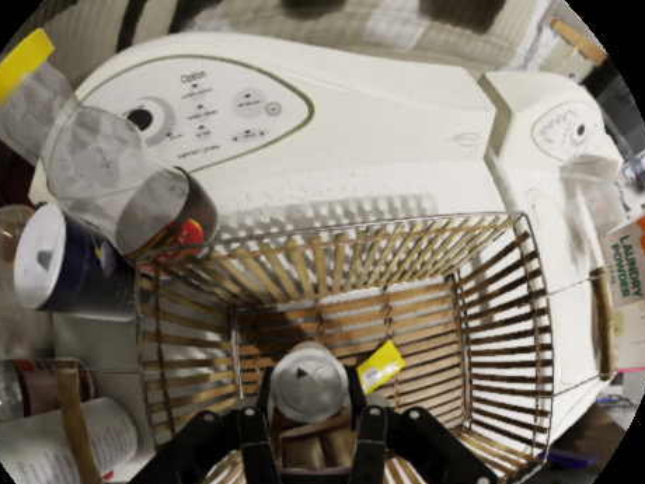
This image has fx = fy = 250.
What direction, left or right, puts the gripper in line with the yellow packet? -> right
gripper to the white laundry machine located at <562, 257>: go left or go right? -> right
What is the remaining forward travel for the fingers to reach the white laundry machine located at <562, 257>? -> 11.6 centimeters
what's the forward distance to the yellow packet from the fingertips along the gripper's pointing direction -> 6.2 centimeters
